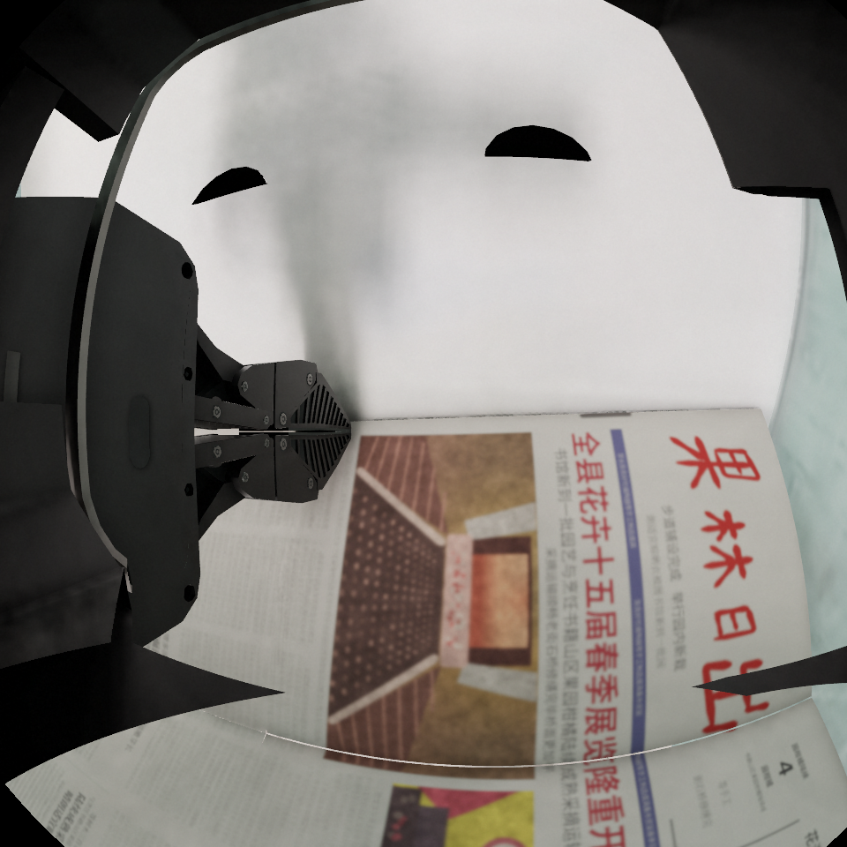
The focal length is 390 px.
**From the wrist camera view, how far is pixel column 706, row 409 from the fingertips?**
It measures 21.3 centimeters.

